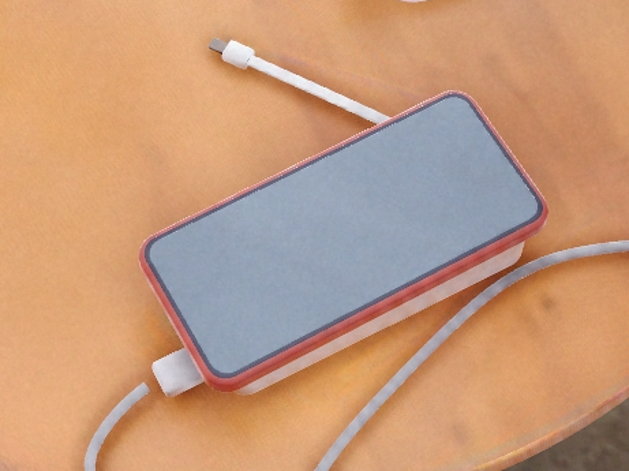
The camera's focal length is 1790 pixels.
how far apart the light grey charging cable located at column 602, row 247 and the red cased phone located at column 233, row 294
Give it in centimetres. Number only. 17.2
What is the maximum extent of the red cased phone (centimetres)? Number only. 16.8
